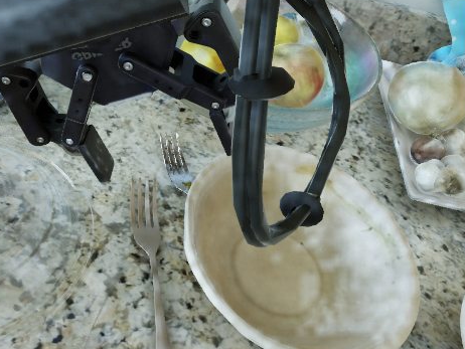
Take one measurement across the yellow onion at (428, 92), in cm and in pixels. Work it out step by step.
True size: about 8.8 cm
Edges: (417, 133), (438, 62)
Size in the image = sqrt((438 - 417)^2 + (133 - 62)^2) = 74 px
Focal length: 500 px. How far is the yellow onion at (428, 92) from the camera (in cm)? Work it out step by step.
Distance = focal length * true size / size in the image = 500 * 8.8 / 74 = 59.5 cm
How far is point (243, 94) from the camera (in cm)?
12.2
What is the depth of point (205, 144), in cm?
56.1
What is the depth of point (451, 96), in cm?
57.9
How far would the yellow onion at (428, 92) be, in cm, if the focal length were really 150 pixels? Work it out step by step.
Distance = focal length * true size / size in the image = 150 * 8.8 / 74 = 17.8 cm
